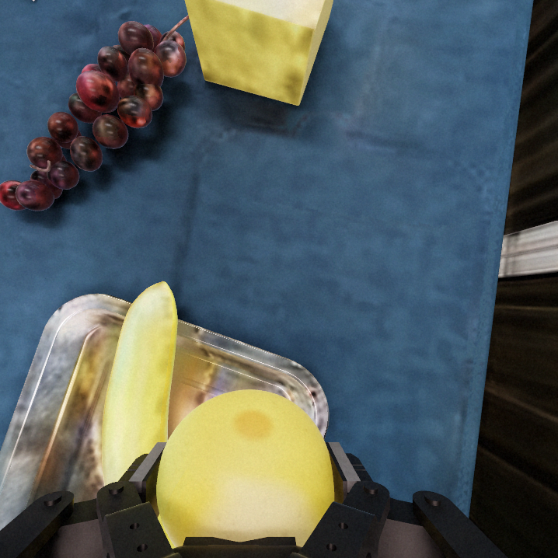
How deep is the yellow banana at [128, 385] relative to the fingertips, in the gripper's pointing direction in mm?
21 mm
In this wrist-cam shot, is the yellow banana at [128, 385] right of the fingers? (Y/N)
N
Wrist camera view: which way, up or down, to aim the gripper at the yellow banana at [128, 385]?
up
